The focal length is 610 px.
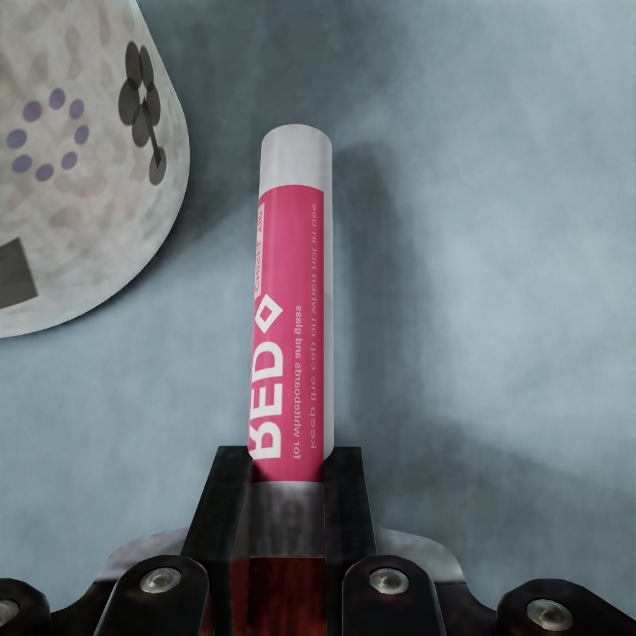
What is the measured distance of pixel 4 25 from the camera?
0.290 feet

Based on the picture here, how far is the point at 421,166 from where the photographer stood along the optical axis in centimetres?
17.1

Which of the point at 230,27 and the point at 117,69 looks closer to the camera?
the point at 117,69

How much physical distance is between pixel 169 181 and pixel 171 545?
91 mm

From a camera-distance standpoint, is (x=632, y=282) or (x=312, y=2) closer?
(x=632, y=282)

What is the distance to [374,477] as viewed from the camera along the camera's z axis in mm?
141

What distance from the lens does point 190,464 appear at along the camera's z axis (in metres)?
0.144

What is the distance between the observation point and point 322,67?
7.11 inches

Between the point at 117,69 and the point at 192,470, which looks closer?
the point at 117,69

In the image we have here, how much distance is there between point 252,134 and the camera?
0.572ft

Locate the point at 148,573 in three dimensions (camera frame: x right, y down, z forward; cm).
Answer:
(-2.2, 3.3, 7.9)

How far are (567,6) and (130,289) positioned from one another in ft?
0.524

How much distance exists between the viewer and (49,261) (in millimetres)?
130

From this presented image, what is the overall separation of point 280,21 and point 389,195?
6.6 centimetres

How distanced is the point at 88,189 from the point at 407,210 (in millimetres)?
83

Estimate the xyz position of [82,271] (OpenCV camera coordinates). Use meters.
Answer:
(-0.054, -0.011, 0.140)

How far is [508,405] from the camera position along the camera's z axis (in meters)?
0.146

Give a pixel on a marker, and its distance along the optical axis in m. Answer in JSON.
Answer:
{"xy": [289, 219], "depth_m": 0.129}
